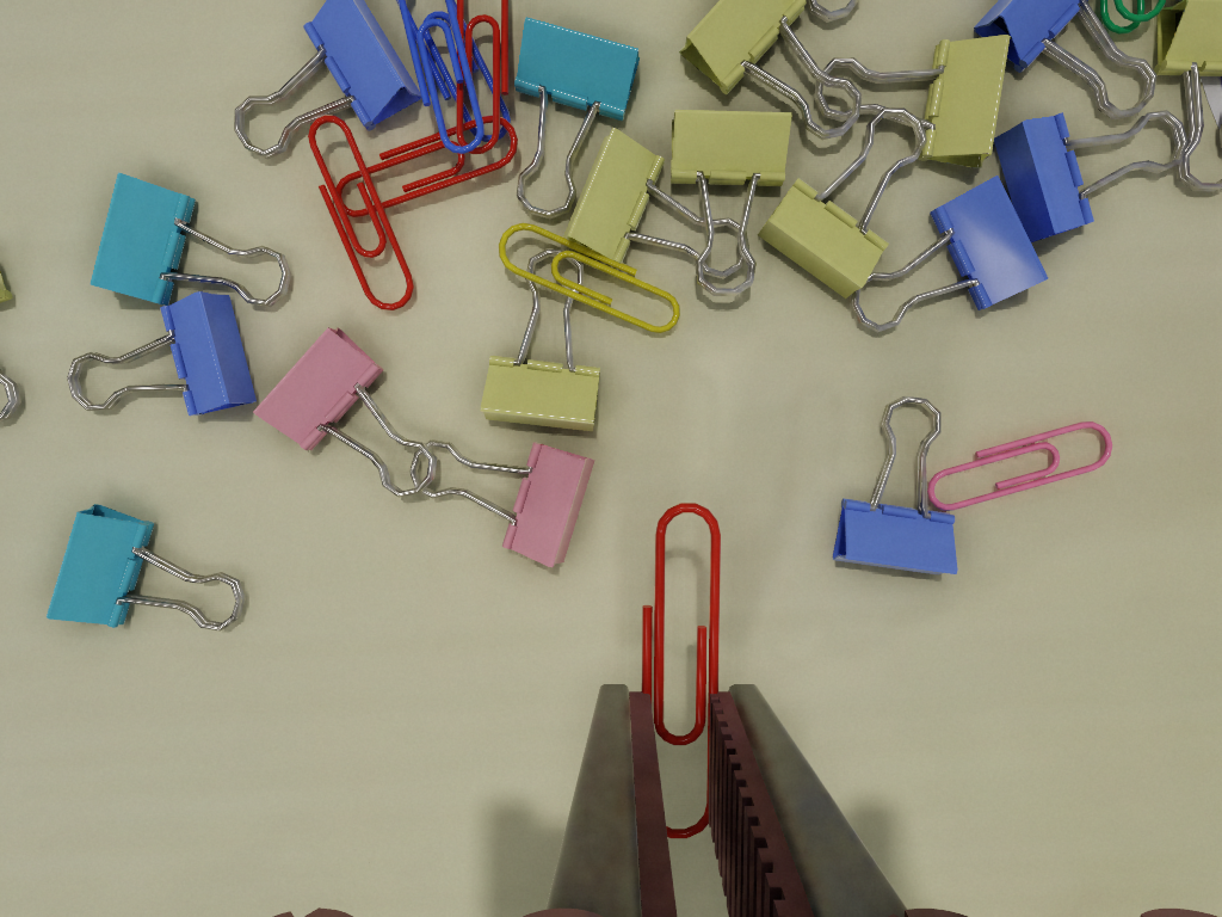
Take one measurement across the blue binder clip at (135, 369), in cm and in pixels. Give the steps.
Real span ≈ 3.1 cm
Opposite edges: (69, 386), (242, 343)
Span in pixels = sqrt((242 - 69)^2 + (386 - 343)^2) = 178 px
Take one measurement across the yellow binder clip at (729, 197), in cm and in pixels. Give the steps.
Real span ≈ 3.0 cm
Opposite edges: (727, 295), (732, 111)
Span in pixels = sqrt((732 - 727)^2 + (295 - 111)^2) = 184 px
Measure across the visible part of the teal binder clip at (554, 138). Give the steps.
Real span ≈ 3.0 cm
Opposite edges: (535, 214), (583, 33)
Span in pixels = sqrt((583 - 535)^2 + (214 - 33)^2) = 187 px
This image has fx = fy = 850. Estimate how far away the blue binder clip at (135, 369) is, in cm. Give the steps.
Distance = focal length * real span / span in pixels = 850 * 3.1 / 178 = 14.8 cm
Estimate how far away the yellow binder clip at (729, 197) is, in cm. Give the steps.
Distance = focal length * real span / span in pixels = 850 * 3.0 / 184 = 13.9 cm
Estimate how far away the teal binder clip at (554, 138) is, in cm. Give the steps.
Distance = focal length * real span / span in pixels = 850 * 3.0 / 187 = 13.6 cm
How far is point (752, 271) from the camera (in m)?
0.144
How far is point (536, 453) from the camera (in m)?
0.148
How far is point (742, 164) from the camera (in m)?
0.144
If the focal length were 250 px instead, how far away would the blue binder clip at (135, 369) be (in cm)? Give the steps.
Distance = focal length * real span / span in pixels = 250 * 3.1 / 178 = 4.4 cm
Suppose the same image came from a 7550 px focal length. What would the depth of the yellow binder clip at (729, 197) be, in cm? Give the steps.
Distance = focal length * real span / span in pixels = 7550 * 3.0 / 184 = 123.1 cm
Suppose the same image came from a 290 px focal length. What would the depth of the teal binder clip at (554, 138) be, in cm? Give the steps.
Distance = focal length * real span / span in pixels = 290 * 3.0 / 187 = 4.7 cm
